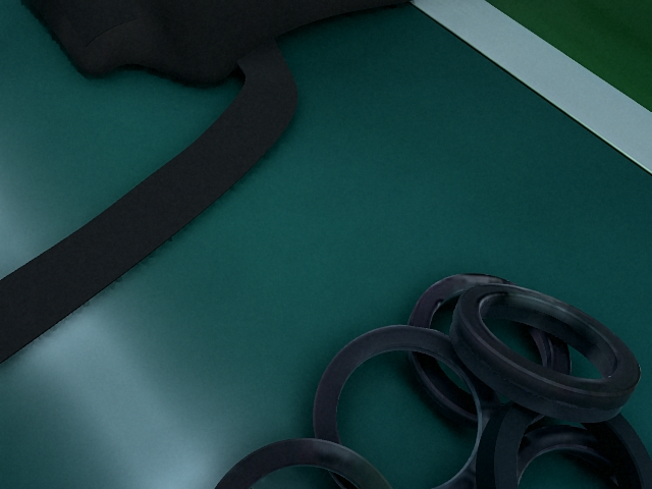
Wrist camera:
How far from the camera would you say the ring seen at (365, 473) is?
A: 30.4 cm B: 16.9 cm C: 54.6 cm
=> B: 16.9 cm
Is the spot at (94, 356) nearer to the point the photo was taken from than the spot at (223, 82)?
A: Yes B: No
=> A: Yes
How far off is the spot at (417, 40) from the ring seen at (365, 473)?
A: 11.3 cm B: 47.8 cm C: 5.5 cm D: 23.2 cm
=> D: 23.2 cm
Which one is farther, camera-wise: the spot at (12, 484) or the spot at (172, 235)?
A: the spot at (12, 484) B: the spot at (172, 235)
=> B: the spot at (172, 235)
